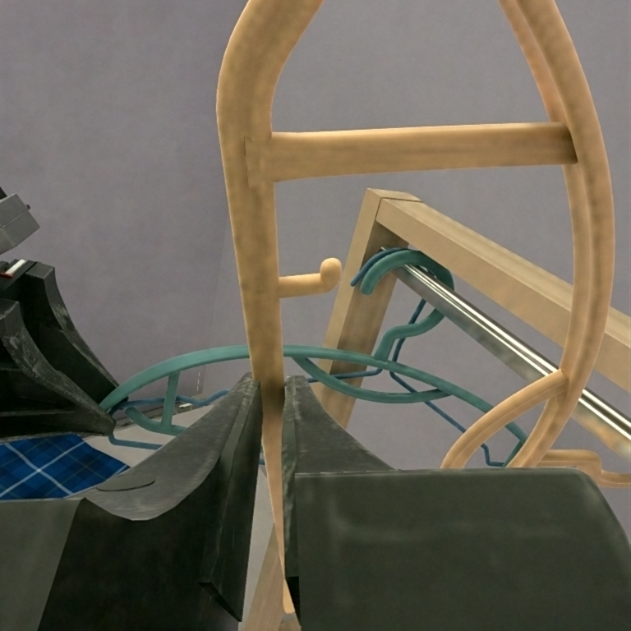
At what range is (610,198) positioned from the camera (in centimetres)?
8.7

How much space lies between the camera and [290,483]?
7.9cm

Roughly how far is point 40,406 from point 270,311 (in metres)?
0.284

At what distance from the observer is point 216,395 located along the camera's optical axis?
36.5cm

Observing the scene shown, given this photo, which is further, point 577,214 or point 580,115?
point 577,214

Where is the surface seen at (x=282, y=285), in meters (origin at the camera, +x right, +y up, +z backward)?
(-0.008, 0.007, -0.105)

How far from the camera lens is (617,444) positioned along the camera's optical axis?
0.189 meters

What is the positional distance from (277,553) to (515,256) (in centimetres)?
38.7

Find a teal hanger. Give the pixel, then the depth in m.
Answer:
(435,319), 0.320 m

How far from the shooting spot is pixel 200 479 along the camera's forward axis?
0.068 meters

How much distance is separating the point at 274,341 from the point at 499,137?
0.067 metres

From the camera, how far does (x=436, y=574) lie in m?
0.028

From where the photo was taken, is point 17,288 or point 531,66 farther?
point 17,288

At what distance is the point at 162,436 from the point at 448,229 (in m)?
0.755

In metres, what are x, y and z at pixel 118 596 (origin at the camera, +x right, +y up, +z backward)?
(-0.016, -0.023, -0.037)

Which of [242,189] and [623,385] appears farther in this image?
[623,385]

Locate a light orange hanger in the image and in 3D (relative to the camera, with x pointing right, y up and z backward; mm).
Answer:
[499, 146], at (33, 31, -84)

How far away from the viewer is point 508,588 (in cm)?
2.7

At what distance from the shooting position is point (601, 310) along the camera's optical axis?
0.115 metres
